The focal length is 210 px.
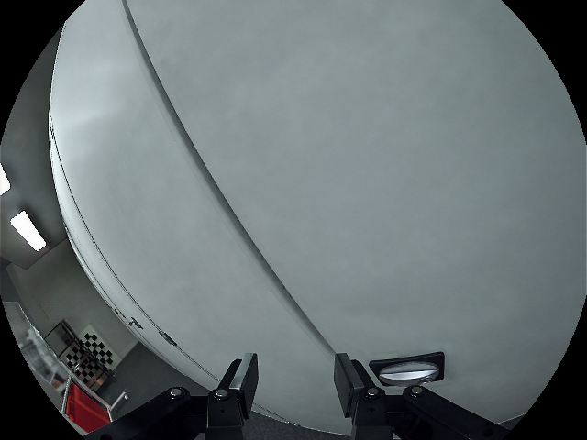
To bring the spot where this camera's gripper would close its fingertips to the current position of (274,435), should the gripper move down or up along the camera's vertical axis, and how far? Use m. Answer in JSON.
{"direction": "down", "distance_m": 1.256}

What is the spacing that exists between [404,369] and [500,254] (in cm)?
16.4

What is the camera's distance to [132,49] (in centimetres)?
10.7

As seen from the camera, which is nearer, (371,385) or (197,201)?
(371,385)

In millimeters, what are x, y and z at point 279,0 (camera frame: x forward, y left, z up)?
(69, 8, 121)

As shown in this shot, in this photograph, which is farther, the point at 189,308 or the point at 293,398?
the point at 293,398

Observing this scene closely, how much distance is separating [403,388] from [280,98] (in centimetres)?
36.8

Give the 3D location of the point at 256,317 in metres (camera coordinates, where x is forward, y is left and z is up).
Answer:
(0.211, 0.041, -0.108)

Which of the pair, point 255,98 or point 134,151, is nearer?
point 255,98

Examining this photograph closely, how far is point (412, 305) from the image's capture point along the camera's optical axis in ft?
0.433

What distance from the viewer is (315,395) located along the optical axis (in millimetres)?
310

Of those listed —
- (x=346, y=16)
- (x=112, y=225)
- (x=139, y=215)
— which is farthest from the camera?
(x=112, y=225)

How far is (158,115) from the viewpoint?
132 millimetres

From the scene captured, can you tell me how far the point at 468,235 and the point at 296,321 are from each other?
0.537 feet

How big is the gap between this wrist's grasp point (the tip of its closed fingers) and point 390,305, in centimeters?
8.4

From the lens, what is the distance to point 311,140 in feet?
0.348

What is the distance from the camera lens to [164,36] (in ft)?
0.315

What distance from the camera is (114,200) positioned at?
0.773 feet

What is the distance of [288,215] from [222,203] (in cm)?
5.5

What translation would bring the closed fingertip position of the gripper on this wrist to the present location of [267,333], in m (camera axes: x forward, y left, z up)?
(0.118, 0.033, -0.047)

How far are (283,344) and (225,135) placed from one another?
0.759ft

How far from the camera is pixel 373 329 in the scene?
15.9 centimetres

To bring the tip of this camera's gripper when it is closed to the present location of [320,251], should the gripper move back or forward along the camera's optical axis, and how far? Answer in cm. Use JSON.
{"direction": "forward", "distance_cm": 3.4}

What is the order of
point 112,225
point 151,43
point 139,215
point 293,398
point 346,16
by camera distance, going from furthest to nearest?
1. point 293,398
2. point 112,225
3. point 139,215
4. point 151,43
5. point 346,16

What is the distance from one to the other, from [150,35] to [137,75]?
4.0 cm

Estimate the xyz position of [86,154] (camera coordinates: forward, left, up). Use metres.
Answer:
(0.228, 0.370, 0.117)

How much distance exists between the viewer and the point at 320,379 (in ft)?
0.822
